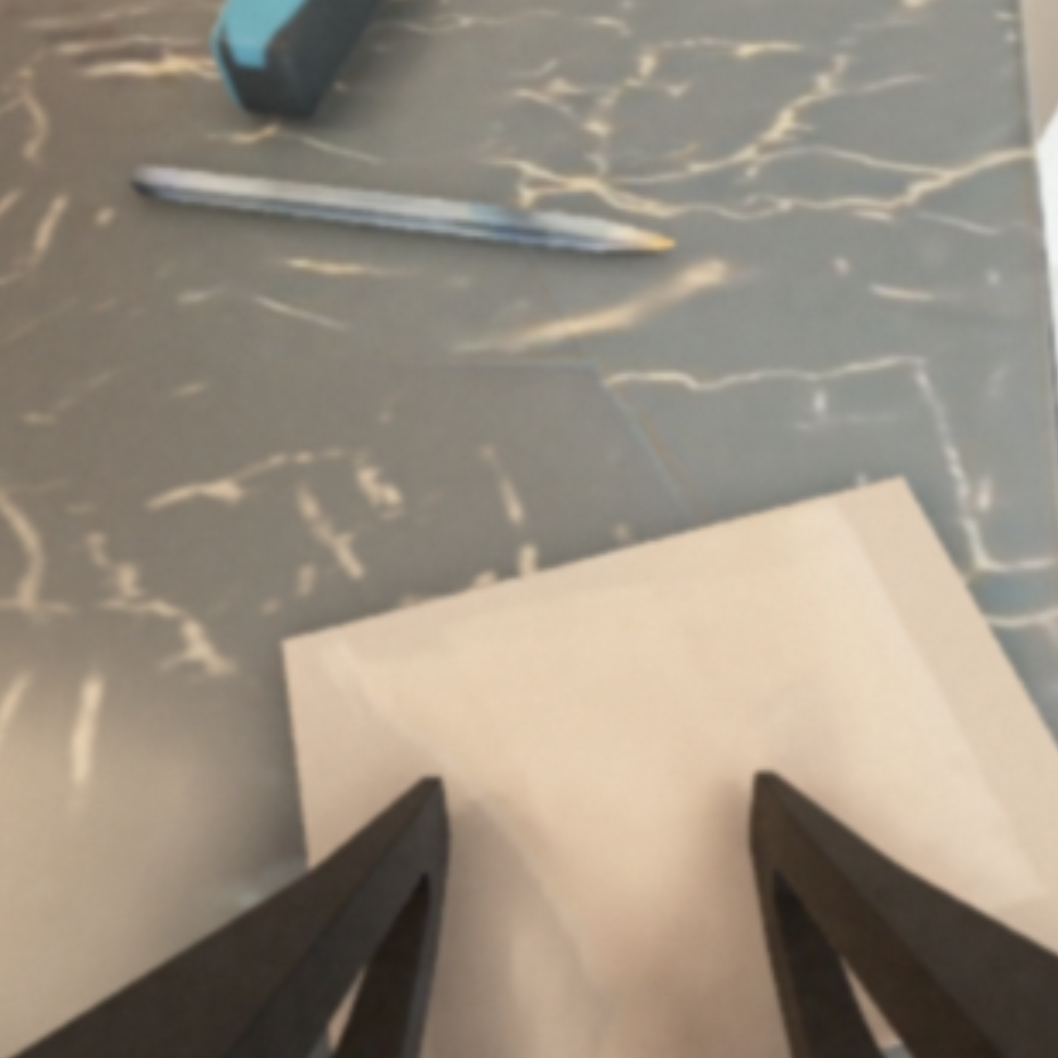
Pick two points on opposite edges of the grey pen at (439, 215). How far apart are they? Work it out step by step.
Actual size ≈ 14.3 cm
Endpoints: (130, 178), (673, 243)
Size in pixels = √((673 − 130)² + (243 − 178)²) = 547 px
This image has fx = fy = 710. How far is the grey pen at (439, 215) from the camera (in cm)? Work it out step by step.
Distance = focal length × actual size ÷ size in pixels = 710 × 14.3 ÷ 547 = 18.6 cm
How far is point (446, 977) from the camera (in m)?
0.108
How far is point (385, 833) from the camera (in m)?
0.088
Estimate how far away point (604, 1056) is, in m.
0.104
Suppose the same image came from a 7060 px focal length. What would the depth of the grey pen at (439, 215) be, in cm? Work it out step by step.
Distance = focal length × actual size ÷ size in pixels = 7060 × 14.3 ÷ 547 = 184.6 cm
